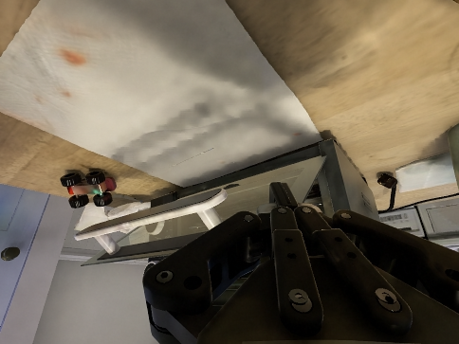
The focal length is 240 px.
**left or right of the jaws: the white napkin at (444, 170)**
right

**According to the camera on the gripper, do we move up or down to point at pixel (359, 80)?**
up

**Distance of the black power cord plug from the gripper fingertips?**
approximately 0.340 metres

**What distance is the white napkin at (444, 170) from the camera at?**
approximately 0.423 metres

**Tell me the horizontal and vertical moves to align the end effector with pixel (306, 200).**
right 0.087 metres, down 0.110 metres

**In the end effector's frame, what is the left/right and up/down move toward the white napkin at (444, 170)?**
right 0.331 metres, down 0.069 metres

